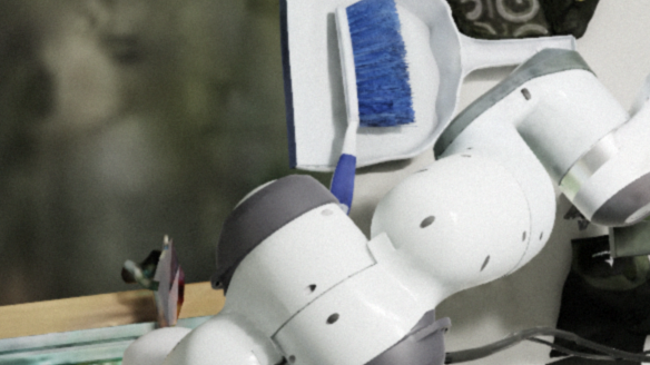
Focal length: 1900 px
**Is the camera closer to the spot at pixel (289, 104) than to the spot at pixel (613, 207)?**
nope

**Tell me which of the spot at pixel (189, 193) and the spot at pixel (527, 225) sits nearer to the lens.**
the spot at pixel (527, 225)

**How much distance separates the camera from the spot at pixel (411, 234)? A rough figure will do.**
1.5m

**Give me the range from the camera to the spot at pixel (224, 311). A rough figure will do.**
1.5m

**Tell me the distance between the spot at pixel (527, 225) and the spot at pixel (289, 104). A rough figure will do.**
0.7m

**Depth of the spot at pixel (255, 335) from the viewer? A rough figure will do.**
1.5m

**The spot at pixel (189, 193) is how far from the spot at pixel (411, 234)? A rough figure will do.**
1.6m

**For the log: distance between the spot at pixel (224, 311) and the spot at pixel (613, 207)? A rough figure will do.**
0.4m

